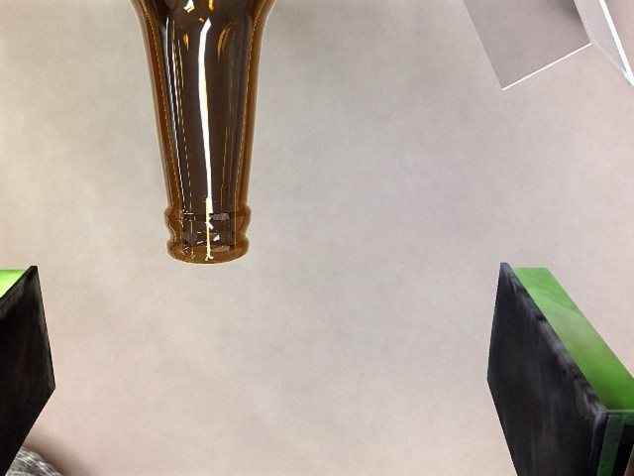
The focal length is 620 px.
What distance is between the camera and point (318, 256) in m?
0.229

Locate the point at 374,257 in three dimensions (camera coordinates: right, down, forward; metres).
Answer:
(0.021, 0.007, 0.229)

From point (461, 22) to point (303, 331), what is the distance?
0.406ft

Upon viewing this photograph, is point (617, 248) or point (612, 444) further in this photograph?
point (617, 248)

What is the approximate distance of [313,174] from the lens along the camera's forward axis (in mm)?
221

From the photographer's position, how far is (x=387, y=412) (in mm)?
247

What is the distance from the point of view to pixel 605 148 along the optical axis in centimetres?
21.8

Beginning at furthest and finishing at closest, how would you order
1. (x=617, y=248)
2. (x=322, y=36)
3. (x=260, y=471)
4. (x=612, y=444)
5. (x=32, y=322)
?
1. (x=260, y=471)
2. (x=617, y=248)
3. (x=322, y=36)
4. (x=32, y=322)
5. (x=612, y=444)

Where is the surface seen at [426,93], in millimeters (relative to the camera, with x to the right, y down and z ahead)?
(38, -49, 213)

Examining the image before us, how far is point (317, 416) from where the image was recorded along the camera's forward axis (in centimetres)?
24.7

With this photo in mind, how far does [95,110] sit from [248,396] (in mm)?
121

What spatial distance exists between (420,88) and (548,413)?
0.501 ft

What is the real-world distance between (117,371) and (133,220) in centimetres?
6.1

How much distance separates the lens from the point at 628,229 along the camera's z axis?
8.90 inches

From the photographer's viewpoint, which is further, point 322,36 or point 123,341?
point 123,341

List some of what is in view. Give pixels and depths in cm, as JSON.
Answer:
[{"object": "brown glass bottle", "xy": [215, 74], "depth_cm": 17.1}]

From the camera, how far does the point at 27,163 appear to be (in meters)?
0.220

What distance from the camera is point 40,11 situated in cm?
20.6
